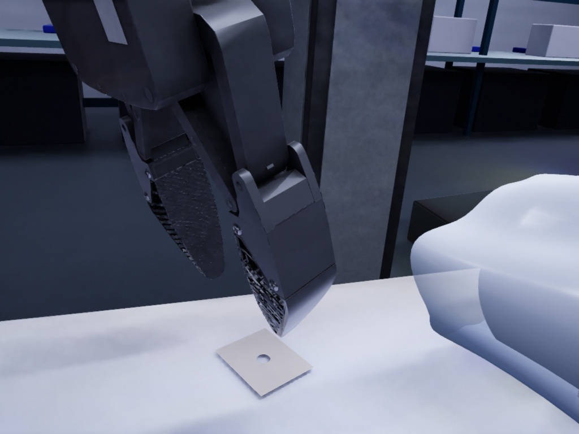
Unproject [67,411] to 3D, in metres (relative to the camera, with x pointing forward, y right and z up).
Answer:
(0.228, -0.109, -0.096)

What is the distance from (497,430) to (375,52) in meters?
0.40

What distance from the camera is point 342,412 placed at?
23.7 cm

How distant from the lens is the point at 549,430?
0.23 metres

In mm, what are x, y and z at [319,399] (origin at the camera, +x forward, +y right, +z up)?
(245, 16, -97)

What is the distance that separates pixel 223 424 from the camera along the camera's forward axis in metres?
0.23

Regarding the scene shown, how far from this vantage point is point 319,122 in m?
0.52

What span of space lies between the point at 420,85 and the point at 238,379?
0.43 m

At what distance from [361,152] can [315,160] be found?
5.9cm

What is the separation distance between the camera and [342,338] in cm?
29.3

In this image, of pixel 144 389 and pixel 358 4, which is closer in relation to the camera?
pixel 144 389

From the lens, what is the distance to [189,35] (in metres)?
0.13

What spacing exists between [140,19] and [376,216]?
1.652 ft

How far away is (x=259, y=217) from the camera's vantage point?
152 millimetres

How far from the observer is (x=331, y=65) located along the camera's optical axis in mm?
498

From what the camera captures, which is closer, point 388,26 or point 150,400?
point 150,400

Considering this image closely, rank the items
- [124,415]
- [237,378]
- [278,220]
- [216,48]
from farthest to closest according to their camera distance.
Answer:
[237,378], [124,415], [278,220], [216,48]
